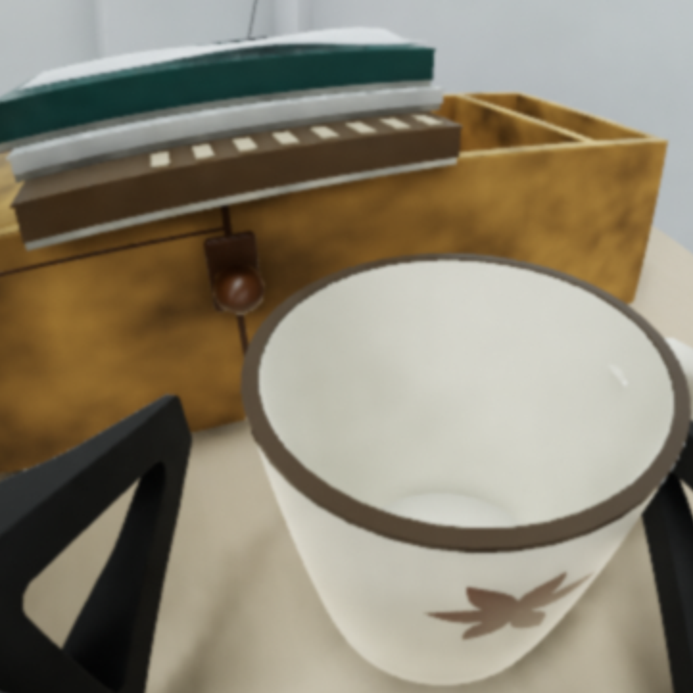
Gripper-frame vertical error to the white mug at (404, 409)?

0.017 m down

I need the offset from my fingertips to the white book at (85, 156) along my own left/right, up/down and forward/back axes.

0.089 m left / 0.048 m up / 0.045 m forward

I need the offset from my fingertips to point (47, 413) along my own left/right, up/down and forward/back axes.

0.123 m left / 0.032 m down / 0.028 m forward

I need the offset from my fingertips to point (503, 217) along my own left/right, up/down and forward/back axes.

0.035 m right / 0.003 m up / 0.106 m forward

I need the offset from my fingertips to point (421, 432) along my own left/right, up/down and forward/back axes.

0.003 m right / 0.027 m down / 0.025 m forward

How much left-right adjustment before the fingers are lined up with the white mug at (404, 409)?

0.002 m left

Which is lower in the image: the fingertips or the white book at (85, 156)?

the fingertips

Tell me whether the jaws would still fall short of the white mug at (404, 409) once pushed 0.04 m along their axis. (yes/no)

no

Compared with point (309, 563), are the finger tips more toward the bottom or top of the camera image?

top

